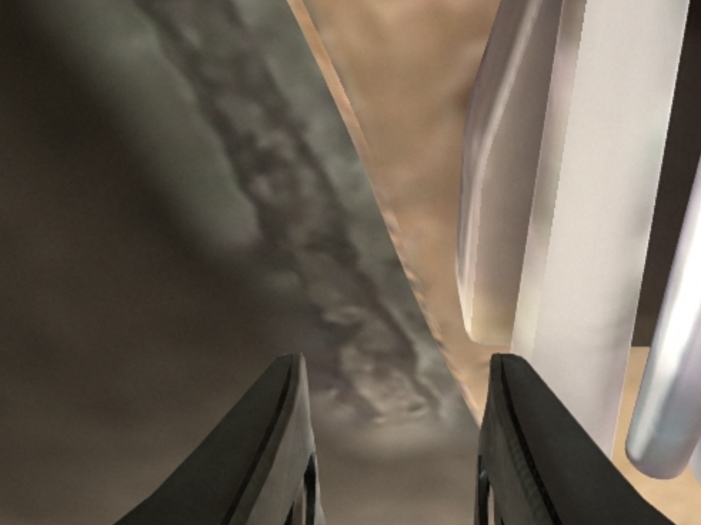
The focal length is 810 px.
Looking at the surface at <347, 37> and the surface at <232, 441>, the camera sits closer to the surface at <232, 441>.
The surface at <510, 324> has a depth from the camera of 15.6 centimetres.
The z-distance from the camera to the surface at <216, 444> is 7.7 centimetres.
